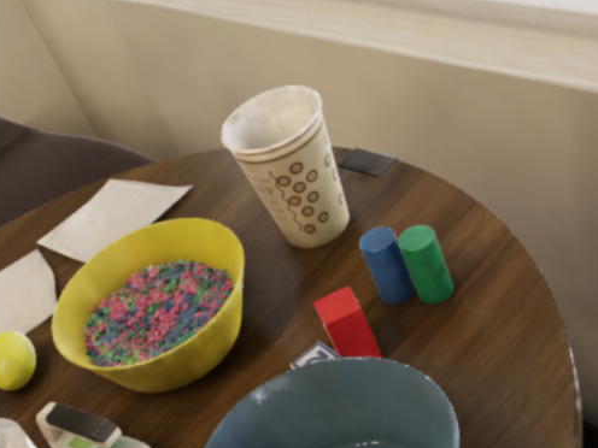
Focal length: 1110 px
Q: Pick the farther one: the yellow bowl at (198, 354) or point (315, 68). Format: JSON
A: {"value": "point (315, 68)"}
Q: Which sits in front relative to the camera, the paper cup at (306, 184) or point (106, 154)? Format: JSON
A: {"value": "paper cup at (306, 184)"}
Q: distance camera the napkin at (100, 214)
Measure in millimetres. Format: JSON
A: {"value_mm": 1150}
